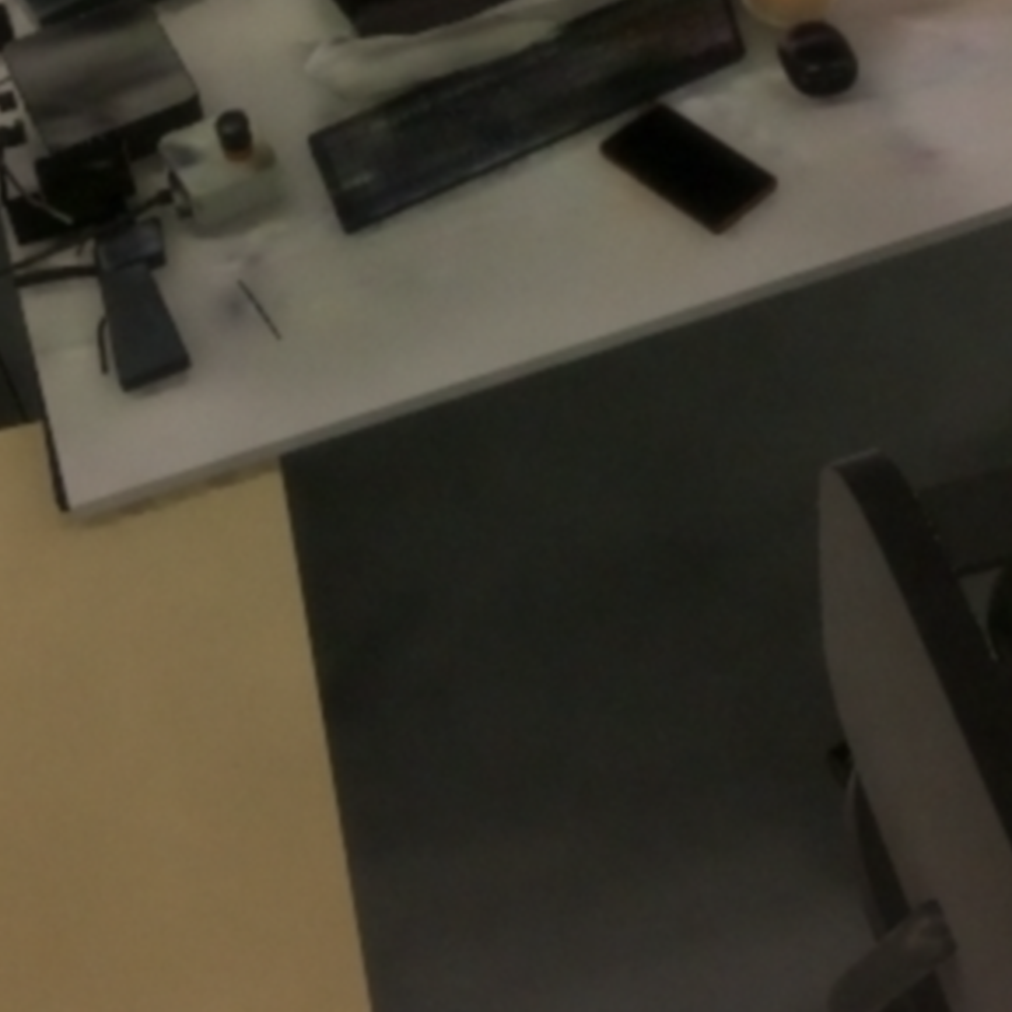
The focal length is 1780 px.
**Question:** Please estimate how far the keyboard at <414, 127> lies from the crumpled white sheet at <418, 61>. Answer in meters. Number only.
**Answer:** 0.07

